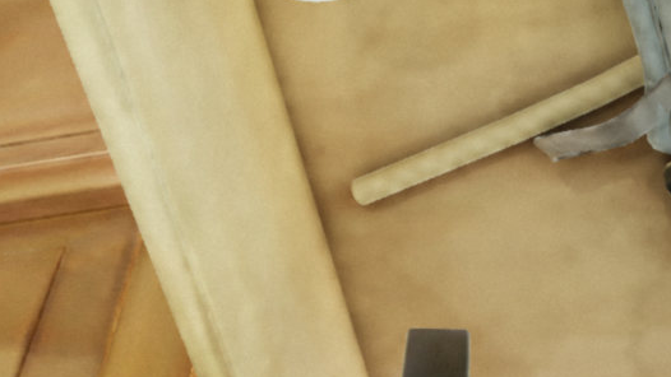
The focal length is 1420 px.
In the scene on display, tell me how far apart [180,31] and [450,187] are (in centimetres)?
14.2

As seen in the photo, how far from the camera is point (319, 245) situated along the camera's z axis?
1.591 feet

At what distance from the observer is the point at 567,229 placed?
1.589 ft

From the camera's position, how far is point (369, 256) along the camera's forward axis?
49.9 cm

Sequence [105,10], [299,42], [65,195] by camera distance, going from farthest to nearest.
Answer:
[65,195]
[299,42]
[105,10]

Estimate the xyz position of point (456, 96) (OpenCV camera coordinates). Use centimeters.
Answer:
(3.9, -3.0, 45.7)

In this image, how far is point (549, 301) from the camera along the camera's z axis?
1.652ft

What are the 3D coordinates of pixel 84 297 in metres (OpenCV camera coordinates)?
(-0.082, 0.036, 0.477)

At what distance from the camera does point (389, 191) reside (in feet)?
1.540

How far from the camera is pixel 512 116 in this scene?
0.452 meters

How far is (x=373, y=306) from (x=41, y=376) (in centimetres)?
12.3

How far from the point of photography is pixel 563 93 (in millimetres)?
445

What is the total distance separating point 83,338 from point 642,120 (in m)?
0.190

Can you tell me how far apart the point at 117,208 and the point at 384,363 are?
114 millimetres

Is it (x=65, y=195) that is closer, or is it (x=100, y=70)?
(x=100, y=70)

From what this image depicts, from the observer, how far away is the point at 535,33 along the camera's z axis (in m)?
0.441

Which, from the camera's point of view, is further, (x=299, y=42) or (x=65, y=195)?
(x=65, y=195)
